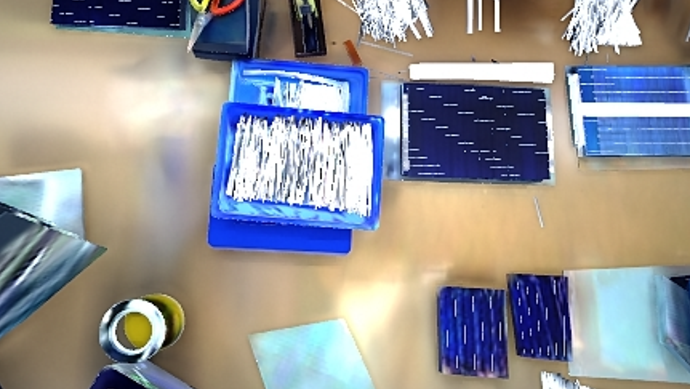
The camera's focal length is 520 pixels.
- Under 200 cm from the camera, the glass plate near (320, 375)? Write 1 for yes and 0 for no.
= 1
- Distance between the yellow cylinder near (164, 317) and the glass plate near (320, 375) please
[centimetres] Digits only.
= 33.8
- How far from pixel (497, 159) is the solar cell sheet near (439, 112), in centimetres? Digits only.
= 16.3
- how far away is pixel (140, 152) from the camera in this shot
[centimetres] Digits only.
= 110.8
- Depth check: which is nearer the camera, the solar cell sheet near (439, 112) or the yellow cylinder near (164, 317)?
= yellow cylinder
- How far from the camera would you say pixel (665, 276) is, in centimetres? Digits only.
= 117.9
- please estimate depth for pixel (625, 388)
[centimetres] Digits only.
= 113.0
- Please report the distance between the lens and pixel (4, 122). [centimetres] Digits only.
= 108.9
